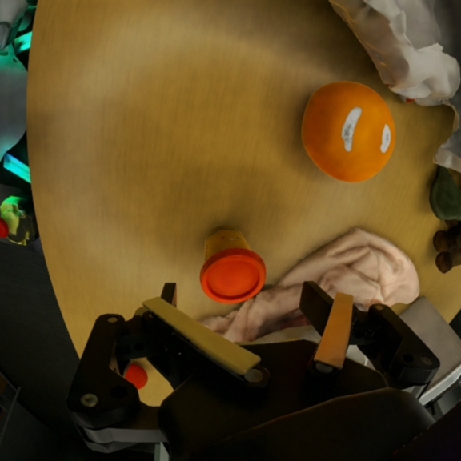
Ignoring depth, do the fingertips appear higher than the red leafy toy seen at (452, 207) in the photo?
No.
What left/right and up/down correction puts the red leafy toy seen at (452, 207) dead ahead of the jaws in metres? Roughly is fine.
0.27 metres right and 0.06 metres up to line up with the red leafy toy seen at (452, 207).
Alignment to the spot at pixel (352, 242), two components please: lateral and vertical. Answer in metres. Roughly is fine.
Approximately 0.13 metres right and 0.01 metres up.
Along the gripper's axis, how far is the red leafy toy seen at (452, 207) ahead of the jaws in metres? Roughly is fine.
0.02 metres or so.
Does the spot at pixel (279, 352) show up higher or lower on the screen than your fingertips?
The spot at pixel (279, 352) is lower in the photo.
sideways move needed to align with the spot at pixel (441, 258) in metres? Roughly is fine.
Close to 0.31 metres right.
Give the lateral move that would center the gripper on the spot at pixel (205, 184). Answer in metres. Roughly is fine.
I'd say 0.02 metres left.
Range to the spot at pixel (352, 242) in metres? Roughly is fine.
Roughly 0.22 metres from the viewpoint.
